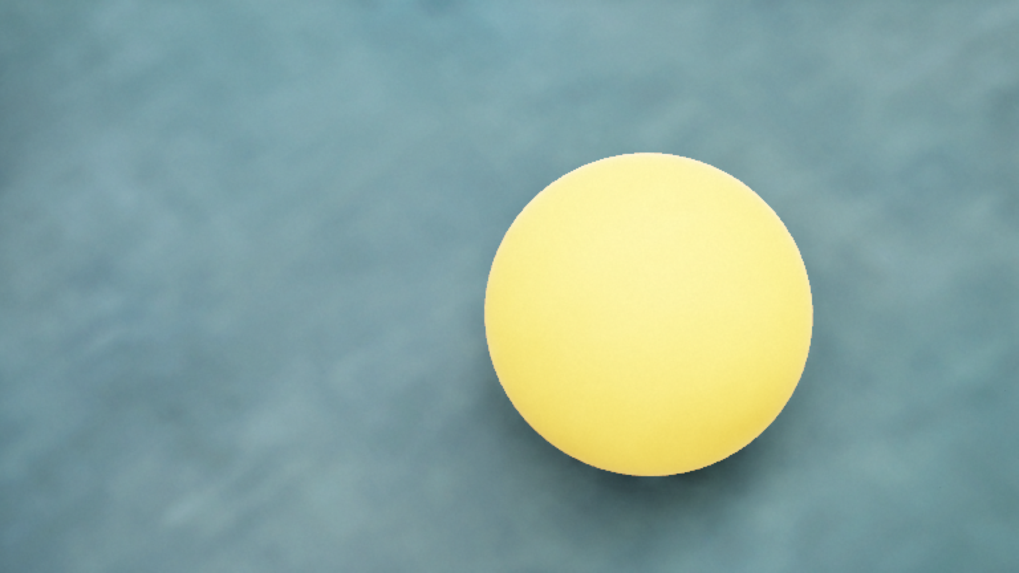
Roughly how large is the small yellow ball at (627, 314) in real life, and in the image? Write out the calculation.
Physical size: about 4.8 cm
Opposite edges: (484, 314), (811, 314)
Apparent size = 811 - 484 = 327 px
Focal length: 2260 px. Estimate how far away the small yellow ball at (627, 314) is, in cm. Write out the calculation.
Distance = focal length * physical size / apparent size = 2260 * 4.8 / 327 = 33.2 cm
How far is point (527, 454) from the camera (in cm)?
36.0
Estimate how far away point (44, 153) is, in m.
0.39
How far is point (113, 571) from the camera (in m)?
0.35
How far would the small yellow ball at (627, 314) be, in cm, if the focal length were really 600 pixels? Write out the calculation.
Distance = focal length * physical size / apparent size = 600 * 4.8 / 327 = 8.8 cm
